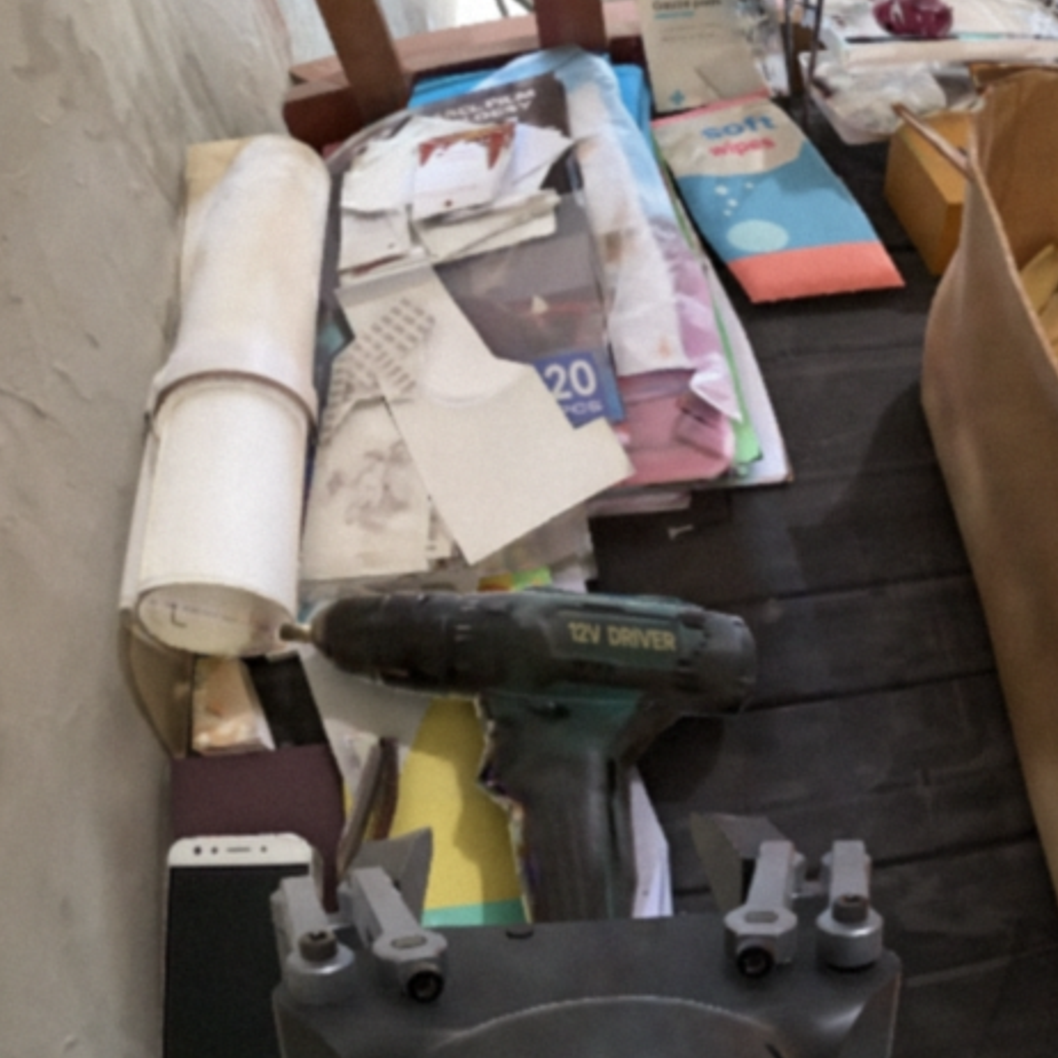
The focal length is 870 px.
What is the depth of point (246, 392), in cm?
40.7
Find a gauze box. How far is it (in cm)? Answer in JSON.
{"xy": [713, 42], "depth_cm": 54.0}
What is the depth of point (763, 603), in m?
0.406
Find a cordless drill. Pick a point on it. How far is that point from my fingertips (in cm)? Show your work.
Where the fingertips would meet: at (561, 827), depth ≈ 23.1 cm
Cordless drill: at (598, 681), depth ≈ 34.9 cm
Ahead = object depth − fingertip depth = 34.9 − 23.1 = 11.8 cm
Right of the fingertips ≈ 2.2 cm
Down from the fingertips ≈ -3.0 cm
Straight-line distance = √(ahead² + right² + down²) = √(11.8² + 2.2² + (-3.0)²) = 12.4 cm
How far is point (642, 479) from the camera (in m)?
0.415
